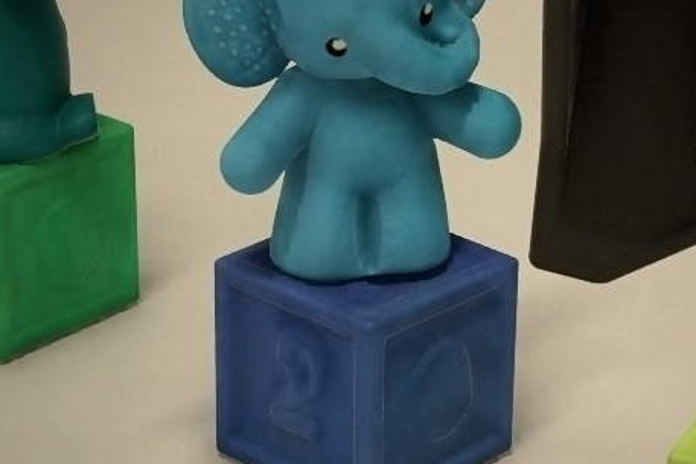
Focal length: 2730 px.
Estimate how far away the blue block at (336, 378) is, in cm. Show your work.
True size ~ 7.4 cm
Edges: (215, 378), (514, 378)
Apparent size = 514 - 215 = 299 px
Distance = focal length * true size / apparent size = 2730 * 7.4 / 299 = 67.6 cm
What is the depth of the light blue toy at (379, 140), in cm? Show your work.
True size ~ 7.0 cm
Edges: (228, 140), (517, 140)
Apparent size = 517 - 228 = 289 px
Distance = focal length * true size / apparent size = 2730 * 7.0 / 289 = 66.1 cm
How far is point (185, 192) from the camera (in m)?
0.832
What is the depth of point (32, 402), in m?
0.704
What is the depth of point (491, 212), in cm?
82.3
